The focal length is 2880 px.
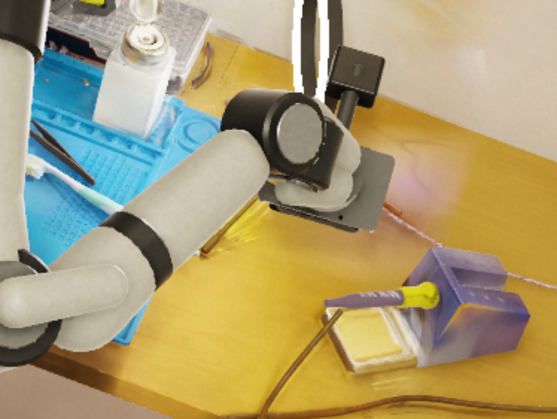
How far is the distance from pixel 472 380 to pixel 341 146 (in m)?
0.38

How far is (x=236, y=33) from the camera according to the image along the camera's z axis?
9.241ft

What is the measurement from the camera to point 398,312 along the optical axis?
259.2 cm

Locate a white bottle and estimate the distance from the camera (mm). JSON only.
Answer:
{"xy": [133, 108], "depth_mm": 2660}

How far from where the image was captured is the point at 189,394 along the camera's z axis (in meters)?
2.50

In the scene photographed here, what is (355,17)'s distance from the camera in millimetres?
2761

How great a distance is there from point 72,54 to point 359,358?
0.43 meters

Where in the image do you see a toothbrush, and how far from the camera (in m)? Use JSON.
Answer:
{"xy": [103, 202], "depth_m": 2.604}

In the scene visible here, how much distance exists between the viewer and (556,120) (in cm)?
277.7

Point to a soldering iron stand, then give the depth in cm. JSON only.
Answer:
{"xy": [432, 333], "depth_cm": 255.9}

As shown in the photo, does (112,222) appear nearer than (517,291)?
Yes

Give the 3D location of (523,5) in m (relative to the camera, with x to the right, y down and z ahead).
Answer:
(0.228, -0.190, 2.695)

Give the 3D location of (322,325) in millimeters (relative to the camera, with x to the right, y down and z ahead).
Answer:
(39, 104, 2581)

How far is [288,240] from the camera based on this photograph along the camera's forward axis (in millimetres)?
2647

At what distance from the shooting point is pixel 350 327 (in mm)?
2570

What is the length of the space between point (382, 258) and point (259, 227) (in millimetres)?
116

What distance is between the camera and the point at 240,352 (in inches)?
100.04

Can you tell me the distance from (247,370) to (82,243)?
459 mm
